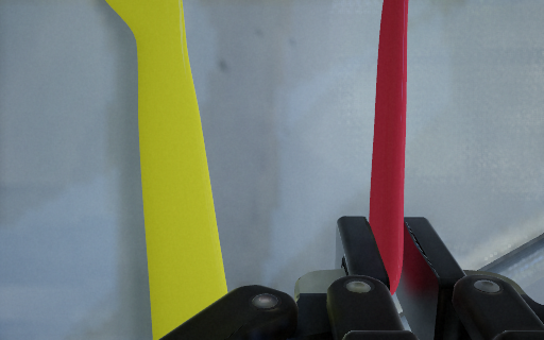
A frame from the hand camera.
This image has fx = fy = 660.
- Please report the distance between the lens and point (211, 156). Answer in centimeters. Just the number.
= 17.4
- At what distance from the camera does point (310, 339) appear? Answer in centimeters. Just the number.
= 11.8
- Could you figure out which of point (468, 79) and point (524, 324) is farther away?
= point (468, 79)
- Point (107, 236) is how far from the camera? Answer in centimeters. Just the number.
= 16.4
- I'm wondering how far point (211, 156) is from point (310, 339). Answer in centimeters. Just the number.
= 6.9
